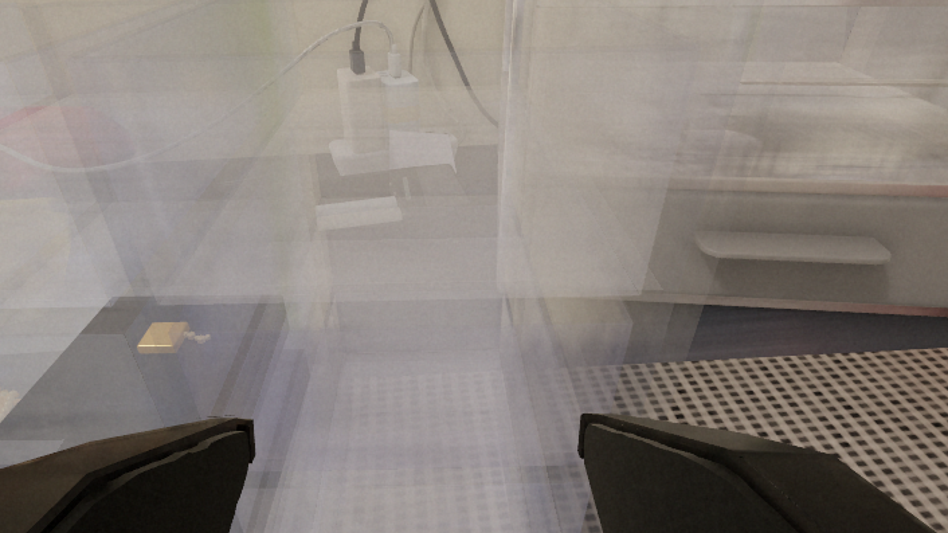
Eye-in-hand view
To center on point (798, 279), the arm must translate right.
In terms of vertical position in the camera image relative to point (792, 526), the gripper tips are further up.
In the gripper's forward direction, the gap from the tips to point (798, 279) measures 17.1 cm.
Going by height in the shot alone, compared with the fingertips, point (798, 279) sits higher.
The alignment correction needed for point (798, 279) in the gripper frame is 16.7 cm right and 2.4 cm down.
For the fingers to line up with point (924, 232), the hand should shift 20.7 cm right.
